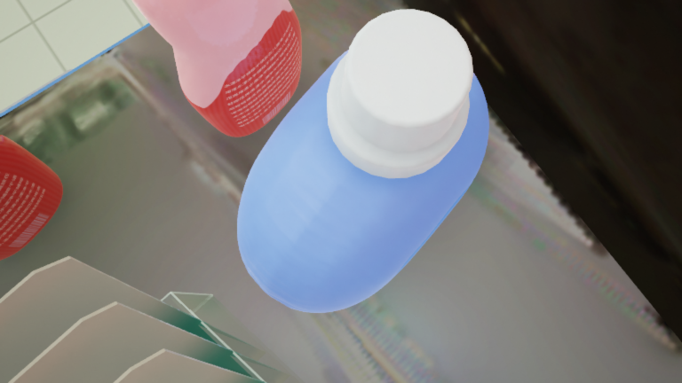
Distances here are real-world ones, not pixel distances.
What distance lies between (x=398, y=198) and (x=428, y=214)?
20mm

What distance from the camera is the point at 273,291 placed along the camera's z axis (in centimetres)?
25.0

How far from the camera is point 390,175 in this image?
202 millimetres

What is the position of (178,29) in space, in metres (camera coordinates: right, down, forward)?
(-0.063, -0.062, 0.209)

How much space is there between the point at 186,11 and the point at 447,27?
95 millimetres

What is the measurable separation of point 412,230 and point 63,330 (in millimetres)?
133

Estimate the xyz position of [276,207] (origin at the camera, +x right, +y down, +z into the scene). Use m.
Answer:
(-0.026, 0.007, 0.220)

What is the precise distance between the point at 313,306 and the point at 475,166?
97 mm

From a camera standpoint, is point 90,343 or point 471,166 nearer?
point 90,343

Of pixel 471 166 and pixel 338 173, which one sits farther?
pixel 471 166

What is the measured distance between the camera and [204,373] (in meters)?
0.18

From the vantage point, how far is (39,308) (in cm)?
16.4

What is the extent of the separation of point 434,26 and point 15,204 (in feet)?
0.81

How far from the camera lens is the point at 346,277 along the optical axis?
0.23 m

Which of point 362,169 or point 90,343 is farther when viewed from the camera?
point 362,169

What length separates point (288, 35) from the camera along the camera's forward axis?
11.03 inches

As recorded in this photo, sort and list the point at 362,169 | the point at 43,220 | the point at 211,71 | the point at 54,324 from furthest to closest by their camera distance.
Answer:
the point at 43,220, the point at 211,71, the point at 362,169, the point at 54,324

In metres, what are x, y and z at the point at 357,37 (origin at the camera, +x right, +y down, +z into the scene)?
(0.005, -0.048, 0.169)

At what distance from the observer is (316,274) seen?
22.4 cm

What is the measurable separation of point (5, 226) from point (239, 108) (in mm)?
144

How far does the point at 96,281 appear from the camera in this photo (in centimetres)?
17.4

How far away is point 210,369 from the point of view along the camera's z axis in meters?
0.18

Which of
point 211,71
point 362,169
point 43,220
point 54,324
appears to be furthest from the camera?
point 43,220
